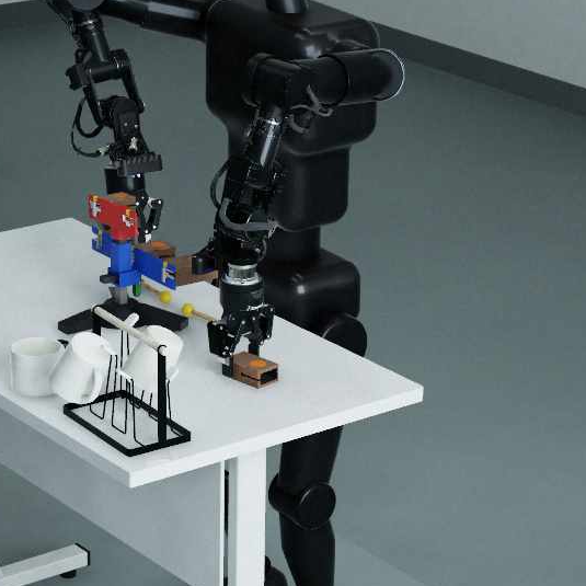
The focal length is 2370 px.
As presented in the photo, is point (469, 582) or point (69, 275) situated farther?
point (469, 582)

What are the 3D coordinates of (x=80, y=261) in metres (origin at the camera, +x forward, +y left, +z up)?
(4.596, 0.411, 0.061)

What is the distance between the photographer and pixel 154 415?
12.743ft

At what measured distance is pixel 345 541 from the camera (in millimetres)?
5160

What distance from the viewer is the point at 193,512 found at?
4.05 meters

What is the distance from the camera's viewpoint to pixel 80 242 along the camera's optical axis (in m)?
4.70

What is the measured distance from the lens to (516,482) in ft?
17.93

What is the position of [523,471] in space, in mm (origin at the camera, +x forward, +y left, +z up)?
(5522, -535, -415)

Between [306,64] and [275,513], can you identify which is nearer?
[306,64]

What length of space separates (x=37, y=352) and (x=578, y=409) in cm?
218.9

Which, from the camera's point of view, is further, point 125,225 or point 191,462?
point 125,225

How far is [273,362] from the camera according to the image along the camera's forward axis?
13.244 feet

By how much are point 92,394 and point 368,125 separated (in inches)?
32.08

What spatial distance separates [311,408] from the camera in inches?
154.99

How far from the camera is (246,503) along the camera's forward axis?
396.7 cm

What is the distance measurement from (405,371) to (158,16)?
1890 mm

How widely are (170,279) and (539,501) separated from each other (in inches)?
59.02
